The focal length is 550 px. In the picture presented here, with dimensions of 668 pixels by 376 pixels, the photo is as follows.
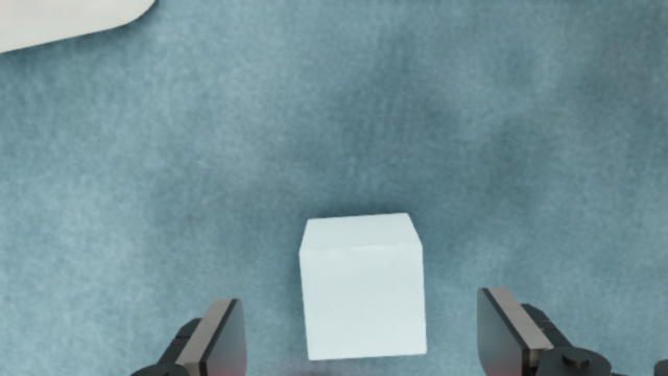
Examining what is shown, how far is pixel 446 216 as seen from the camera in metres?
0.20

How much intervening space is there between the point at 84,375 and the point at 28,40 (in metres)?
0.12

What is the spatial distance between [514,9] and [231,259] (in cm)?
13.0

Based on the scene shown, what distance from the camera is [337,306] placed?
16.3cm

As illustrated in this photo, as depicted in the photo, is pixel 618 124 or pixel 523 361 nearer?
pixel 523 361

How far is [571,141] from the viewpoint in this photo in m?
0.19

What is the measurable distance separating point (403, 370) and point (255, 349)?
0.06m

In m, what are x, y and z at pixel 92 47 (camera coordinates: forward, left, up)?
(0.186, 0.082, 0.048)

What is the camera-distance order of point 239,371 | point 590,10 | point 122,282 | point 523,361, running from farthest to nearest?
point 122,282 > point 590,10 > point 239,371 > point 523,361

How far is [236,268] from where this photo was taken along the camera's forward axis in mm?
201

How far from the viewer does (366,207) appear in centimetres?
19.5

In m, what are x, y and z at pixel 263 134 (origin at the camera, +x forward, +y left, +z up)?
(0.191, 0.025, 0.019)

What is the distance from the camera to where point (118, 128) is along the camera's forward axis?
192 millimetres

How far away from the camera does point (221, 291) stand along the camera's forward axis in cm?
20.3

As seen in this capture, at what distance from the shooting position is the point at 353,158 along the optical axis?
192mm

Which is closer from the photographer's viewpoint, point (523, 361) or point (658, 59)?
point (523, 361)

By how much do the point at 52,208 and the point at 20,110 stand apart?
3.6cm

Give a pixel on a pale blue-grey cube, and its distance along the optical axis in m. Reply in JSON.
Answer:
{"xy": [384, 302], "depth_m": 0.163}
